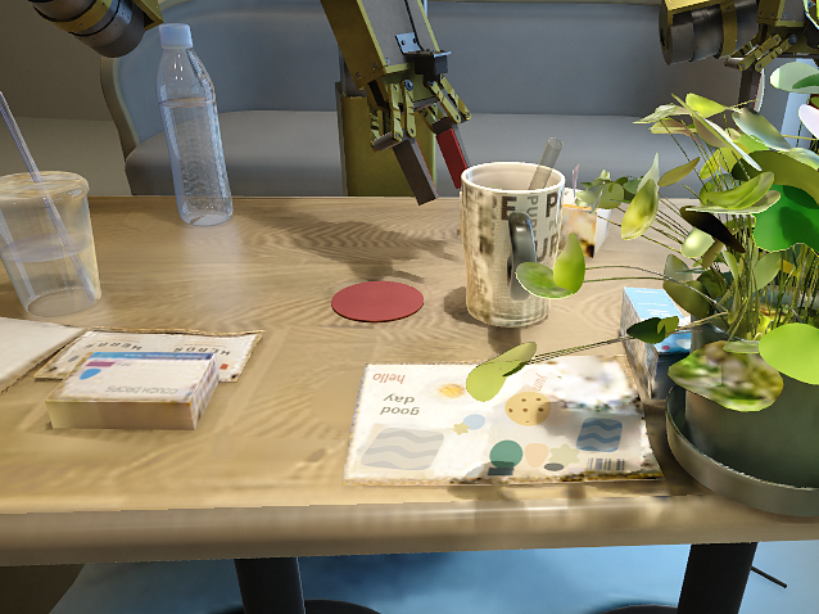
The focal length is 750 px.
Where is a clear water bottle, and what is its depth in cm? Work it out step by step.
Pixel: (190, 114)
Edges: (177, 49), (207, 225)
Apparent size = sqrt((207 - 177)**2 + (225 - 49)**2) = 179 px
True size ~ 19.2 cm
Depth = focal length * true size / apparent size = 750 * 19.2 / 179 = 80.4 cm
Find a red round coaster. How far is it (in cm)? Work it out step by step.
Pixel: (398, 297)
Edges: (331, 301), (423, 301)
Apparent size = 423 - 331 = 92 px
True size ~ 8.8 cm
Depth = focal length * true size / apparent size = 750 * 8.8 / 92 = 71.7 cm
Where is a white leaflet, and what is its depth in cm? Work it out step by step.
Pixel: (428, 407)
Edges: (351, 427), (644, 416)
Apparent size = sqrt((644 - 351)**2 + (427 - 416)**2) = 293 px
True size ~ 21.7 cm
Depth = focal length * true size / apparent size = 750 * 21.7 / 293 = 55.5 cm
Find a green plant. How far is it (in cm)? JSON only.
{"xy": [809, 371], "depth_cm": 32.5}
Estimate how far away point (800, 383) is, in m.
0.433
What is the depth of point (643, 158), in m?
2.029
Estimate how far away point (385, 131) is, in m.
0.706
